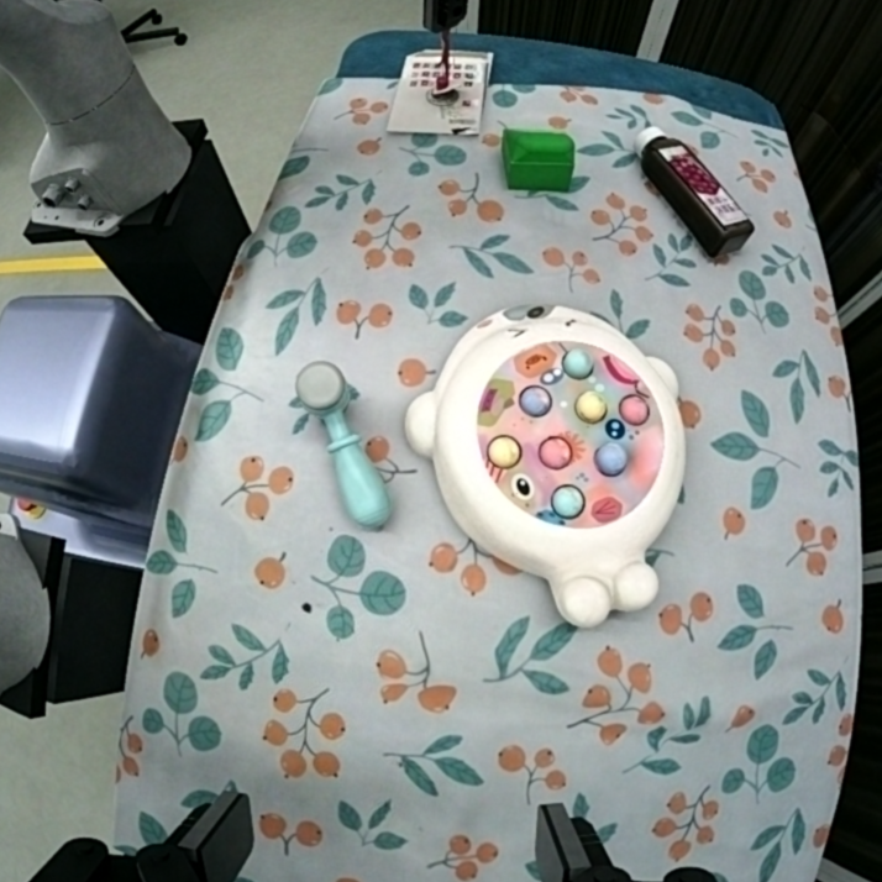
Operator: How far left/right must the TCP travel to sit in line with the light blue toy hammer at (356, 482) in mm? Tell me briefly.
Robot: From here, 47 millimetres to the left.
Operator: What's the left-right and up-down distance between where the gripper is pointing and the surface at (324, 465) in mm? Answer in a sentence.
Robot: Adjust 80 millimetres to the left and 137 millimetres up.
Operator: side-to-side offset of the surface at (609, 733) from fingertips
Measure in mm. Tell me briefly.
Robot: Looks like 146 millimetres to the right.
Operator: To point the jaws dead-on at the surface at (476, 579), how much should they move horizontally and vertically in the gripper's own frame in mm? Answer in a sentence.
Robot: Translate 42 millimetres to the right and 47 millimetres up.
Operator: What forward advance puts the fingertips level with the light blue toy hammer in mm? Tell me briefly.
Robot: Approximately 246 millimetres.
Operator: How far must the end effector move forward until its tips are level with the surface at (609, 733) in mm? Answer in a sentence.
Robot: It's 250 millimetres.
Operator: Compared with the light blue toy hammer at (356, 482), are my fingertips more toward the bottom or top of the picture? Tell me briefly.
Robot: The fingertips are nearer the bottom of the picture than the light blue toy hammer at (356, 482).
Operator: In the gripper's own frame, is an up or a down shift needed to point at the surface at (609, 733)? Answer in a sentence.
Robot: For pointing at the surface at (609, 733), the required vertical shift in the end effector's frame is down.
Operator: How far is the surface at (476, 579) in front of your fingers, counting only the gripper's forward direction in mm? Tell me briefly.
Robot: Around 271 millimetres forward.
